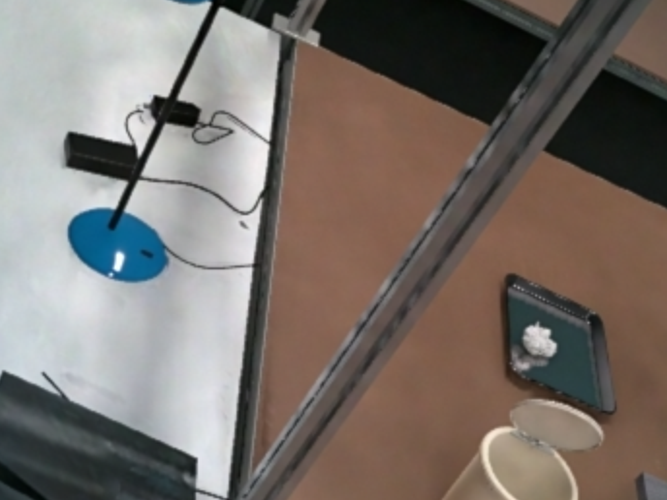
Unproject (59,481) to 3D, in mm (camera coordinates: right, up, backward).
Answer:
(-296, -250, -1243)

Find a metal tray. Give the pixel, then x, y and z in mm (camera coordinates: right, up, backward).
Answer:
[588, 382], at (424, -221, -1900)

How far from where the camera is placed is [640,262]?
7.549 ft

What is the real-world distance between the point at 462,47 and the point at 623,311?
4.378ft

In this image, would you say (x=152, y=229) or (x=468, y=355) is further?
(x=468, y=355)

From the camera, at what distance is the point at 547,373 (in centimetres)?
186.6

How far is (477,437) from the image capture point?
1.669 meters

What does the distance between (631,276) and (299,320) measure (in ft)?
2.787

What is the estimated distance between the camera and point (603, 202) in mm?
2421

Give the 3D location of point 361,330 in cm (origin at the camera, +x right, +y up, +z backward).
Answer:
(3.0, -8.4, -120.6)

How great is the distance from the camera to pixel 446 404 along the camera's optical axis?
5.550ft

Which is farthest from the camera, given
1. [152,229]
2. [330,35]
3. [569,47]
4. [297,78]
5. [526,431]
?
[330,35]

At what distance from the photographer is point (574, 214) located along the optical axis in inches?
91.36

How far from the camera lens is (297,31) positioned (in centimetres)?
231.9

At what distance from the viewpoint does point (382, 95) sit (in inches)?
90.80

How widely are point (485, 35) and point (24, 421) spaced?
2.244 meters

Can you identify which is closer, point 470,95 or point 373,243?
point 373,243

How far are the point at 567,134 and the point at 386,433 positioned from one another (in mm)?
2029
